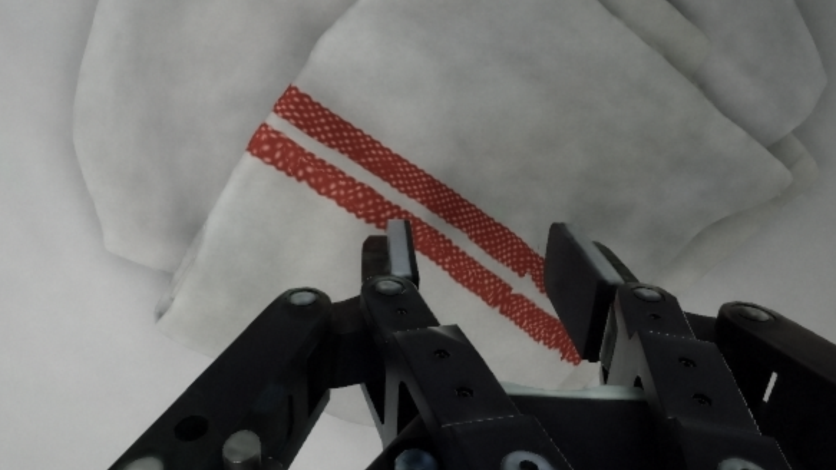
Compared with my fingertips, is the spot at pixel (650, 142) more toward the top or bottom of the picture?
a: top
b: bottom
a
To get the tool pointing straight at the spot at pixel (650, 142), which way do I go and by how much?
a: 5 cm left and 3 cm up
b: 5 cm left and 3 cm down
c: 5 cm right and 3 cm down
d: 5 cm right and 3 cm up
d
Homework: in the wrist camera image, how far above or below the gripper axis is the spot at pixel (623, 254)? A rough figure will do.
1 cm down.
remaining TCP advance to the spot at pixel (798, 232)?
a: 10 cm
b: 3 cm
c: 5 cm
c
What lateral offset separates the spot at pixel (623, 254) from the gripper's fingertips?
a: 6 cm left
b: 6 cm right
b
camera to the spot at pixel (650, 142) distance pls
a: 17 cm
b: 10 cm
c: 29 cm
a
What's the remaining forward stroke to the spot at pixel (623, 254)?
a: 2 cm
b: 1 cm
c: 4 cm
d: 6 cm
a
